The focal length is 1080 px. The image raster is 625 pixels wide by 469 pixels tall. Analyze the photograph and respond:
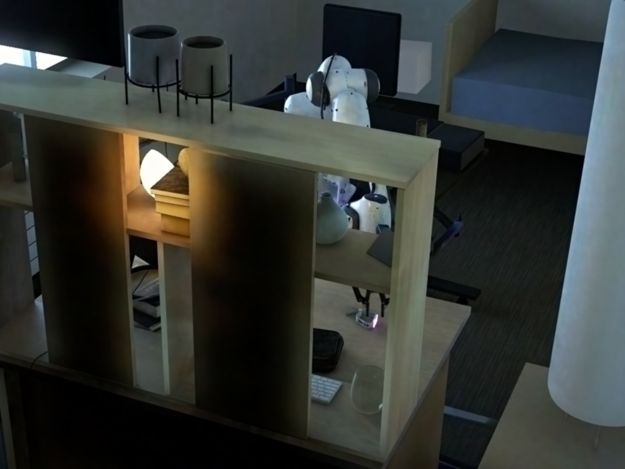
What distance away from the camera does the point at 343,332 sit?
3.13 metres

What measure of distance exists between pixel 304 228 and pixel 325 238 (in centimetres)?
14.7

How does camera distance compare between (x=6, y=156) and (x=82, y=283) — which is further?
(x=6, y=156)

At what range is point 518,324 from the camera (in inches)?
180.63

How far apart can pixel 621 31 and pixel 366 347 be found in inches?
47.32

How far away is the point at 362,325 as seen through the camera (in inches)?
124.41

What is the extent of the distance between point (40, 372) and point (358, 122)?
112.6cm

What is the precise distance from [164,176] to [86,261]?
0.32m

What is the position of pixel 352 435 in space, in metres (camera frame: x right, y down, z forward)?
(0.099, 0.500, 2.676)

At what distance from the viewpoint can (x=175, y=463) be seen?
2982mm

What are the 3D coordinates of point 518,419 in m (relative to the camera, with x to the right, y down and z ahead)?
(0.543, 0.488, 2.839)

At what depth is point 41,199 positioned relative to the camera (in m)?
2.68

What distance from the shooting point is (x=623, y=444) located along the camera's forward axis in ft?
9.05

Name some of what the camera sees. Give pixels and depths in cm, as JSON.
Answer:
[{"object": "plant pot", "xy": [160, 67], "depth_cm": 252.7}]

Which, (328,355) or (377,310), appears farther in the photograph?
(377,310)

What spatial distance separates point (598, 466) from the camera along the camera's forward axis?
2.68 m

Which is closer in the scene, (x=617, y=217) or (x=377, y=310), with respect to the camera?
(x=617, y=217)

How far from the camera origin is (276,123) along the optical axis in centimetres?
252.7
